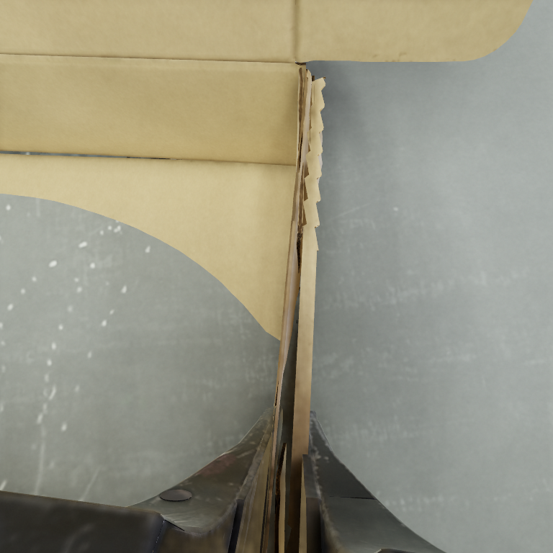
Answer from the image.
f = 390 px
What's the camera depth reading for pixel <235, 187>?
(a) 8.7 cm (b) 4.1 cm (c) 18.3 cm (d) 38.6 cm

c

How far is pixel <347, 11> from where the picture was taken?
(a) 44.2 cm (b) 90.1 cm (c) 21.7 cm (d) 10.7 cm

d

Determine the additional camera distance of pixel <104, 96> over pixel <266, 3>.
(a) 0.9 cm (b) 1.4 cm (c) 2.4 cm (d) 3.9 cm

d

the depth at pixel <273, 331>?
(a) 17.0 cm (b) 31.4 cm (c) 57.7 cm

a

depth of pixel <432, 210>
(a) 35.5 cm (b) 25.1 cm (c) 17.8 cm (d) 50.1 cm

c

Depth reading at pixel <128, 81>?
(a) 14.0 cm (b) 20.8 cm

a

